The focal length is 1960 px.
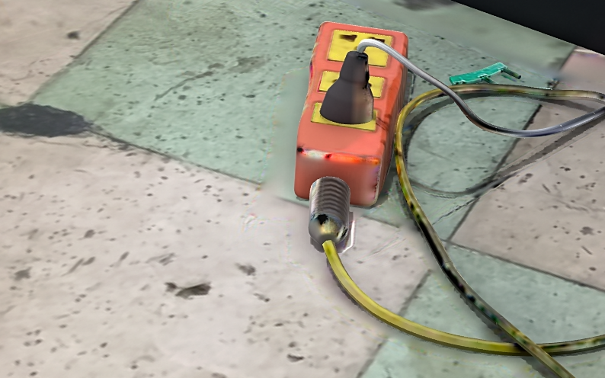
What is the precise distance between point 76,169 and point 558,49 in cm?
36.2

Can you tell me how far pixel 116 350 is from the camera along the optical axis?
3.545 feet

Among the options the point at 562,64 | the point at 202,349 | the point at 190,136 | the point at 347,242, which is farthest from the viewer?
the point at 562,64

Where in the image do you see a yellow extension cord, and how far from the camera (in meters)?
[459, 282], 1.135 meters

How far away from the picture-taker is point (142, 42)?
1349 millimetres

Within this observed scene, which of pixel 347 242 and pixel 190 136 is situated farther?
pixel 190 136

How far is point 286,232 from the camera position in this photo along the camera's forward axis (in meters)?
1.178

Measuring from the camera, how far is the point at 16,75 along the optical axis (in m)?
1.305

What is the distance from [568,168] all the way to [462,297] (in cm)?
15.7

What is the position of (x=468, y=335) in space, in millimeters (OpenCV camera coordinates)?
(94, 83, 1108)

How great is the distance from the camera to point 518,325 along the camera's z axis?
44.00 inches

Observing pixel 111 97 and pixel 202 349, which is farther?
pixel 111 97

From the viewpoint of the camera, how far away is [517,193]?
1224 mm

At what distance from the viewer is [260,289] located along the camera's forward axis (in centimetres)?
113.2

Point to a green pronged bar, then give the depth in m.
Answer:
[497,70], 1.337 m

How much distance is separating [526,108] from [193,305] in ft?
1.006

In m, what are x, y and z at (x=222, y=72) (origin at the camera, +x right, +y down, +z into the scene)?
(-0.054, -0.078, 1.322)

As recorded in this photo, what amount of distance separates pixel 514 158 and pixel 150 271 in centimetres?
26.1

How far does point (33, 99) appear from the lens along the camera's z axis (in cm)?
128.2
